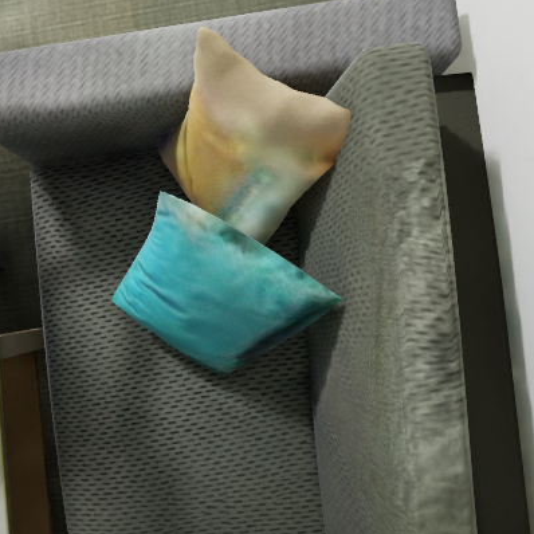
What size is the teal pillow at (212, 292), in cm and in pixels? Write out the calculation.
Physical size ≈ 26.8 cm
Edge pixels: (143, 246), (284, 340)
Size in the image = √((284 − 143)² + (340 − 246)²) = 169 px
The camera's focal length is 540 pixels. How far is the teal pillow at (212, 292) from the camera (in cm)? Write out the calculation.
Distance from the camera = focal length × physical size ÷ size in the image = 540 × 26.8 ÷ 169 = 85.6 cm
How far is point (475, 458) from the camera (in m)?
0.795
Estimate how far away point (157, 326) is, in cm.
90.2
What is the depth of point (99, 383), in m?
1.004
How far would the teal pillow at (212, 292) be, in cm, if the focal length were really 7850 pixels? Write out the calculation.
Distance from the camera = focal length × physical size ÷ size in the image = 7850 × 26.8 ÷ 169 = 1244.9 cm
